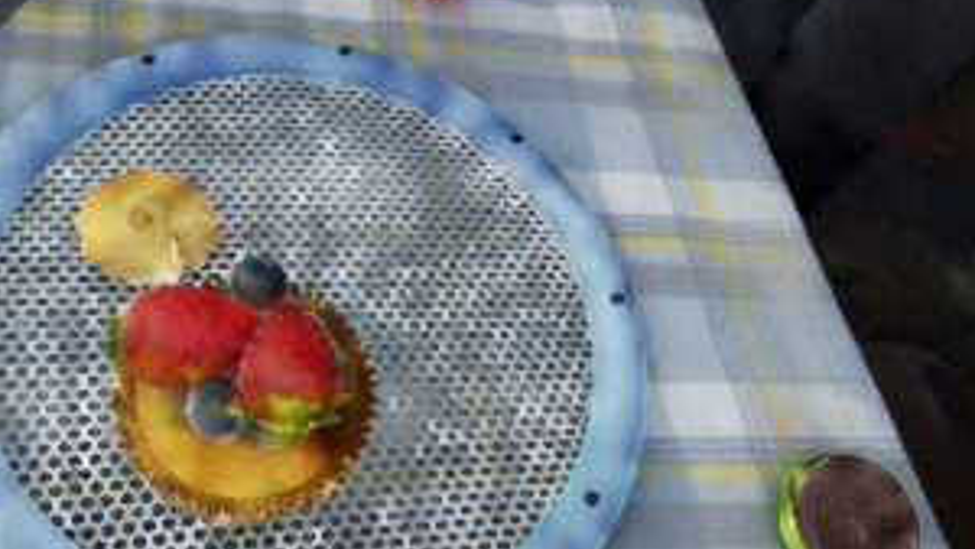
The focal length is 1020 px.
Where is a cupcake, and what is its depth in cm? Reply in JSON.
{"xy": [242, 391], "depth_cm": 23.8}
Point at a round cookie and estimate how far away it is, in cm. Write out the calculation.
Position in the image: (147, 206)
Edges: (74, 227), (216, 227)
Span in the image = 216 - 74 = 142 px
True span ≈ 4.3 cm
Distance = focal length * true span / span in the image = 1020 * 4.3 / 142 = 30.9 cm
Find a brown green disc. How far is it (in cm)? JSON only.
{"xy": [840, 505], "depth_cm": 32.5}
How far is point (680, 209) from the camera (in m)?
0.40
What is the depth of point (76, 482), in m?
0.28
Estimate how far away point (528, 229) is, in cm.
36.4
